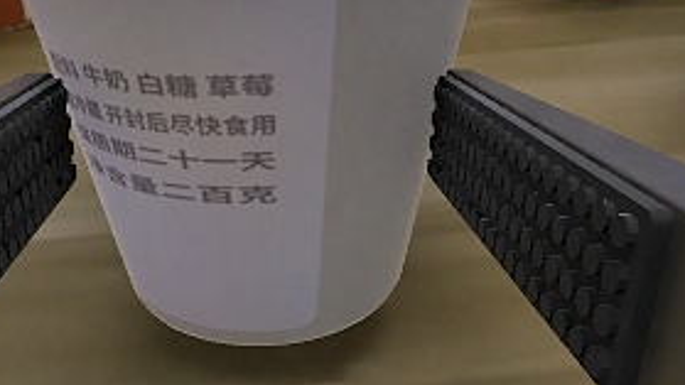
**Checking: how far is the spot at (x=295, y=111) from my camera right now? Answer in cm. Just the number.**
11.1

**Taking depth into account, what's the distance between the spot at (x=371, y=114) and the spot at (x=261, y=131)? Answer in cm. Just the number.**
2.0

**Guess how far the spot at (x=344, y=187) is from the lens. Answer in cm. Just the number.**
12.4

**What's the depth of the spot at (x=276, y=101) in this frame? Answer in cm. Just the number.**
10.9

**Judging from the image, how far is the spot at (x=295, y=111) from the spot at (x=344, y=187)? Answer in cm. Just the number.**
2.0

**Give me the depth of the spot at (x=62, y=128). Answer in cm. Just the number.**
11.5

**20 centimetres — is the spot at (x=261, y=131) closer than that to the camera? Answer yes or no.**
yes

